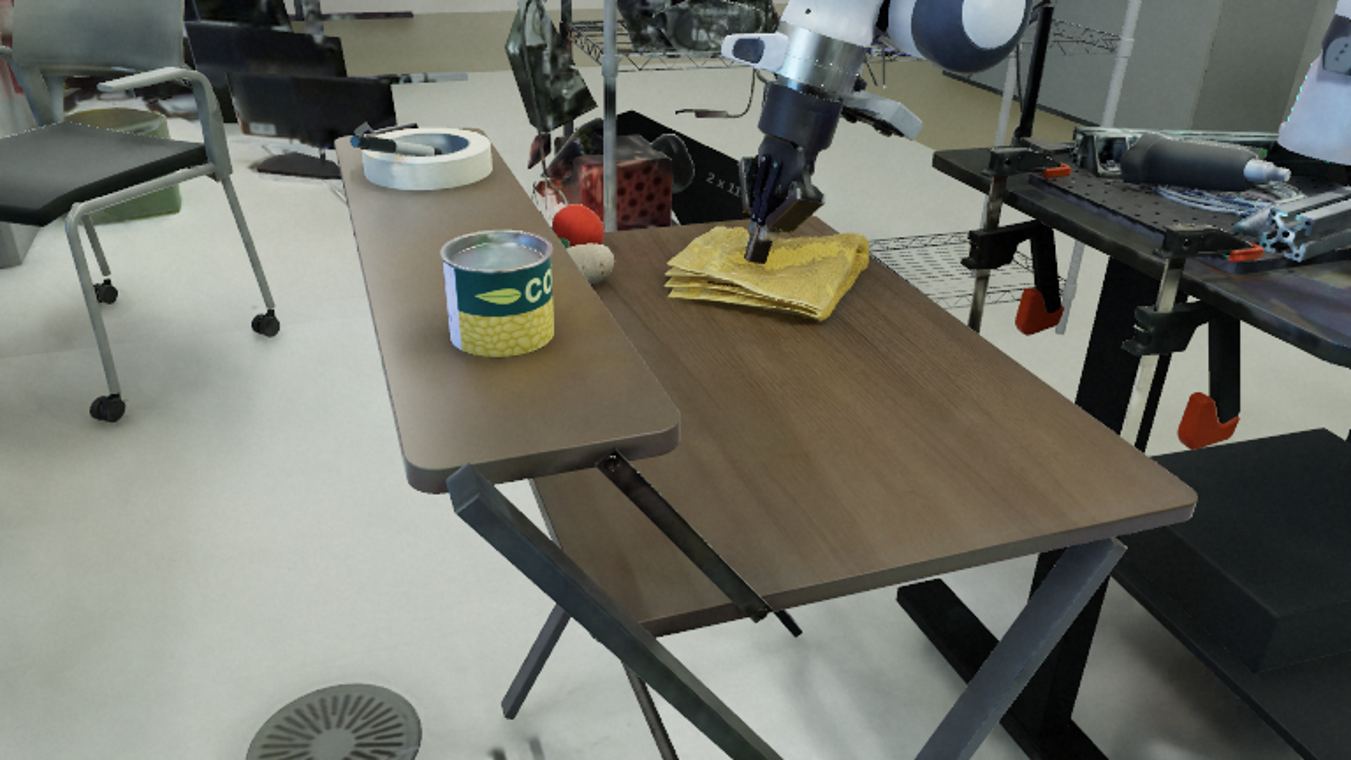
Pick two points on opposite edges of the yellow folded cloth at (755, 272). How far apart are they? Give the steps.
Real size ~ 19.2 cm
Edges: (672, 268), (858, 277)
Size in pixels = sqrt((858 - 672)**2 + (277 - 268)**2) = 186 px
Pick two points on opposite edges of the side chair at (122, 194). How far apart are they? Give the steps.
Real size ~ 46.7 cm
Edges: (19, 223), (232, 164)
Size in pixels = sqrt((232 - 19)**2 + (223 - 164)**2) = 221 px
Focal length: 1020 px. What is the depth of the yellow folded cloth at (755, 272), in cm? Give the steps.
Depth = focal length * real size / size in pixels = 1020 * 19.2 / 186 = 105.3 cm
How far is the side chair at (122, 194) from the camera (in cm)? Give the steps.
Depth = focal length * real size / size in pixels = 1020 * 46.7 / 221 = 215.5 cm
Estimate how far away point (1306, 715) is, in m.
1.277
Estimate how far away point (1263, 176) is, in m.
1.020
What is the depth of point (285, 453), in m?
2.049
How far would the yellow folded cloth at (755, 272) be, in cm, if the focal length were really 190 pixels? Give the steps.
Depth = focal length * real size / size in pixels = 190 * 19.2 / 186 = 19.6 cm
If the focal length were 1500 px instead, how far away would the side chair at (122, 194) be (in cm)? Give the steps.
Depth = focal length * real size / size in pixels = 1500 * 46.7 / 221 = 317.0 cm
